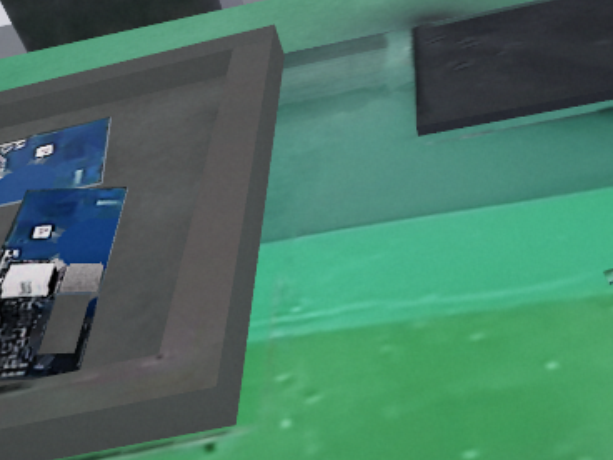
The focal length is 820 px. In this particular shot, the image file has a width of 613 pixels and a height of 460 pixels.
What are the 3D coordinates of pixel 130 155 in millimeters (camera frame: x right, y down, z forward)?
(-71, -30, 341)

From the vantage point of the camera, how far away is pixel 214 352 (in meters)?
0.22

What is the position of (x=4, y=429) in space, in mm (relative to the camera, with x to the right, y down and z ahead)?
(-77, 51, 216)

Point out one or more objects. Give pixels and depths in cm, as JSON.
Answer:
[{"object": "blue circuit board", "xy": [39, 270], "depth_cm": 27.6}]

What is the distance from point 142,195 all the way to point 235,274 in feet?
0.28

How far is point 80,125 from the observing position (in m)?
0.35

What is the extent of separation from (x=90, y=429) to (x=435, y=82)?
0.18m

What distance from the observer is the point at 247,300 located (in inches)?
9.74

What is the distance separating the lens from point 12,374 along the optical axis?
0.24m

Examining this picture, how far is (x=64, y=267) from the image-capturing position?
28.0 cm

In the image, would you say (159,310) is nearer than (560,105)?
Yes

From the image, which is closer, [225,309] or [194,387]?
[194,387]

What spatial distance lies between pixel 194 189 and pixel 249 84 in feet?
0.19

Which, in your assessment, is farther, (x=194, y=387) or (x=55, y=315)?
(x=55, y=315)

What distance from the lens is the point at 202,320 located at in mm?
227

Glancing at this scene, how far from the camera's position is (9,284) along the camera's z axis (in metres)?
0.27

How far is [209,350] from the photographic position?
21.7cm
